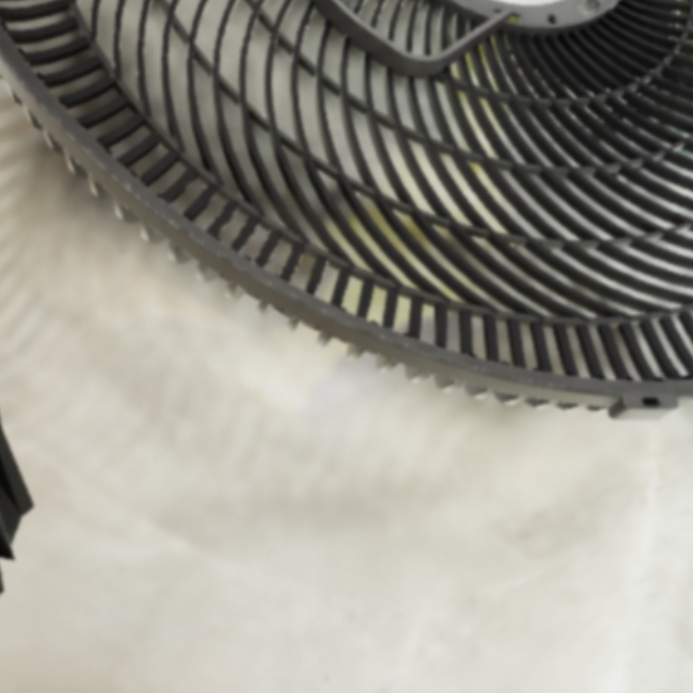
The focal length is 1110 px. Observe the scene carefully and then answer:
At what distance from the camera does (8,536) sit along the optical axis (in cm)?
11.3

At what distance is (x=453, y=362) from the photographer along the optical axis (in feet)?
1.12

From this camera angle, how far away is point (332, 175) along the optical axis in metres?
0.42

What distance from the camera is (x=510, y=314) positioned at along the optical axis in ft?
1.36

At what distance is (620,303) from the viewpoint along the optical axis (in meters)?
0.43

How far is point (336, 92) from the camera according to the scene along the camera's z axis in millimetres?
434

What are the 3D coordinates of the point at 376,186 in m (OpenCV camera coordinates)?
(0.012, -0.061, 0.420)

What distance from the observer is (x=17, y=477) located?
11.3 cm

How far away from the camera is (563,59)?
0.47m

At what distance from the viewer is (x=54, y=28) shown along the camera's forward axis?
0.41 metres
